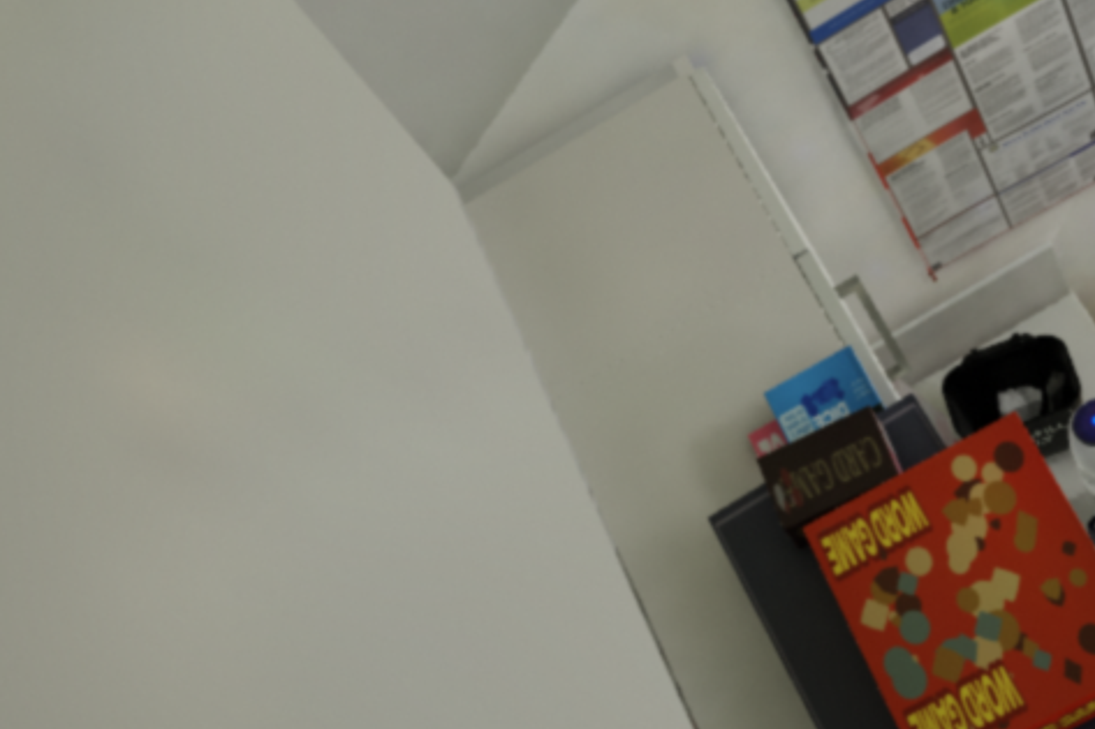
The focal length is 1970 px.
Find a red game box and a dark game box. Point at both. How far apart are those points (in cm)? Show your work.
Red game box: pixel (985, 558), depth ≈ 174.3 cm
Dark game box: pixel (825, 457), depth ≈ 184.9 cm
Difference in the image plane ≈ 15.8 cm
Depth difference = 184.9 - 174.3 = 10.6 cm
Straight-line distance = sqrt(difference in the image plane^2 + depth difference^2) = sqrt(15.8^2 + 10.6^2) = 19.0 cm
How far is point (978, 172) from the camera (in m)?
2.724
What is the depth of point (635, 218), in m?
2.220
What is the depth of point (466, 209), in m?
2.310
